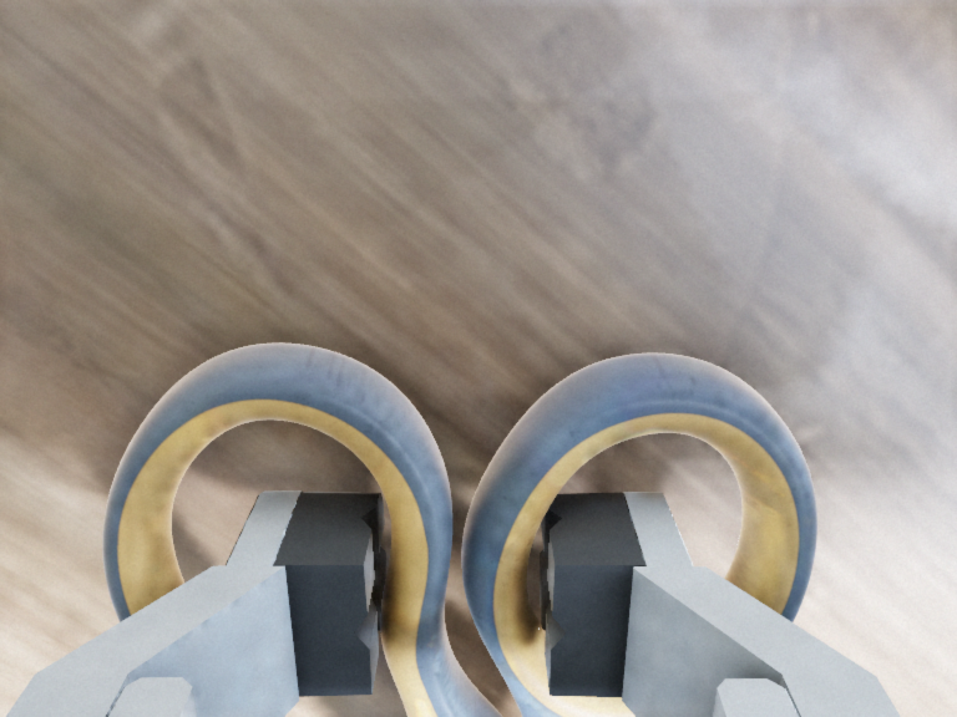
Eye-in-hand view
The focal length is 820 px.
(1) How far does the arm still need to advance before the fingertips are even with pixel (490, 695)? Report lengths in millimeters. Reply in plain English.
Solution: Projected onto the approach axis, the distance from the fingertips to pixel (490, 695) comes to 17 mm.
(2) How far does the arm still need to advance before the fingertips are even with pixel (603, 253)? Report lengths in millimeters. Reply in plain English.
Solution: Projected onto the approach axis, the distance from the fingertips to pixel (603, 253) comes to 16 mm.
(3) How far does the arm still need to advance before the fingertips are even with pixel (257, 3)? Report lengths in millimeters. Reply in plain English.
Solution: Projected onto the approach axis, the distance from the fingertips to pixel (257, 3) comes to 15 mm.
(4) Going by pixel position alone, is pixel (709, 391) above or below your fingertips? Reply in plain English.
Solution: In the photo, pixel (709, 391) is above the fingertips.
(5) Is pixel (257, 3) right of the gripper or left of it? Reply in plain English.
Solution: The lateral correction needed for pixel (257, 3) is to the left.
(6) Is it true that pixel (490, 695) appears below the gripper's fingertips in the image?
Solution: Yes.
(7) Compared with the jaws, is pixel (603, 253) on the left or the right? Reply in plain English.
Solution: Pixel (603, 253) lies to the gripper's right.
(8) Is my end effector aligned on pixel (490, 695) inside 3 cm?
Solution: No.
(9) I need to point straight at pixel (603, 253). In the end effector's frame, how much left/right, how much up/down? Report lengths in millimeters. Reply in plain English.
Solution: Aligning the claw with pixel (603, 253) in the gripper frame takes 18 mm right and 33 mm up.
